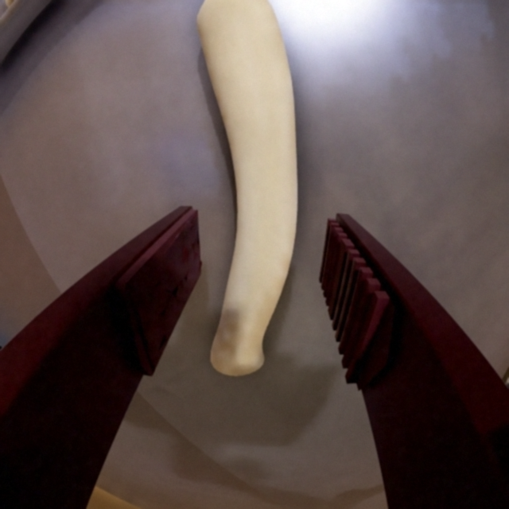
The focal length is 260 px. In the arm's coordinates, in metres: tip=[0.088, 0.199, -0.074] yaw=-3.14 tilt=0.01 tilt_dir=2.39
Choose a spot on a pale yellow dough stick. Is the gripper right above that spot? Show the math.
Pale yellow dough stick: at (254, 137)
Where the gripper would land: (264, 222)
Error right in the image ~ -0.005 m
Error up in the image ~ 0.031 m
Image right, in the arm's axes = (cos(yaw), sin(yaw)) = (cos(-3.14), sin(-3.14)) = (-1.000, -0.002)
Image up, in the arm's axes = (-sin(yaw), cos(yaw)) = (0.002, -1.000)
Move = error right * image right + error up * image up = -0.005 * (-1.000, -0.002) + 0.031 * (0.002, -1.000) = (0.005, -0.031) m
Target = tip + move = (0.088, 0.199) + (0.005, -0.031) = (0.093, 0.168) m
Length of the move = sqrt(0.005**2 + (-0.031)**2) = 0.031 m
Lined up (within 0.02 m)? 0.031 >= 0.02, so no
